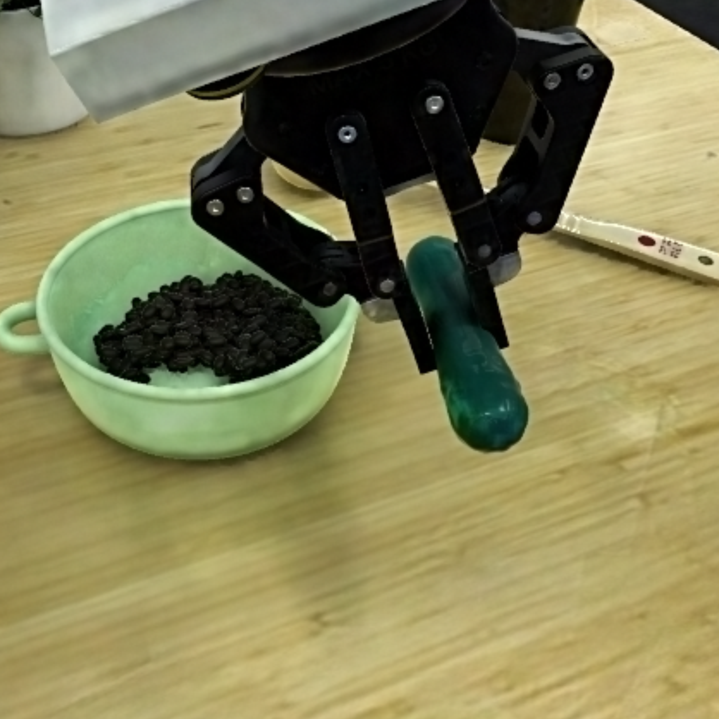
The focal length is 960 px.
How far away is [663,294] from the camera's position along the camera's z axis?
0.56 metres

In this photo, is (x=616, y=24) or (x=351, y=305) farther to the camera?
(x=616, y=24)

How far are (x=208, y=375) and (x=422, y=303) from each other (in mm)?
167

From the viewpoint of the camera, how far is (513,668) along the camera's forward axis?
37.6 centimetres

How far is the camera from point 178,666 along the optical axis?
370 mm

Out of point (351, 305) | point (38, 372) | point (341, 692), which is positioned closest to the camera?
point (341, 692)

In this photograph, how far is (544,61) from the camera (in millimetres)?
284

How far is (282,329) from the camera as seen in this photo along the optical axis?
1.657 feet

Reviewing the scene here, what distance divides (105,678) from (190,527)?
78mm

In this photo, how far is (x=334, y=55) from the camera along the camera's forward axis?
0.24 meters

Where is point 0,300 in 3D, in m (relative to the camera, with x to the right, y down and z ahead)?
(-0.201, -0.033, 0.535)

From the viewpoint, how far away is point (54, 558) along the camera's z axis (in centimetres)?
40.6

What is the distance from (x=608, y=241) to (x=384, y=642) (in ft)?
0.99

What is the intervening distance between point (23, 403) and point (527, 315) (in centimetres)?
27.4

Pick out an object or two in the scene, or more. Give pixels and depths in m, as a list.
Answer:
- dark bean [190, 346]: 0.487 m
- light green bowl [136, 253]: 0.520 m
- beige spoon [570, 224]: 0.587 m

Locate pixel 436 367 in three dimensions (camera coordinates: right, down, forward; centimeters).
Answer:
(2.7, 0.3, 34.5)

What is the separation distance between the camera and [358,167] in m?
0.29

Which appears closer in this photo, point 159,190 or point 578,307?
point 578,307
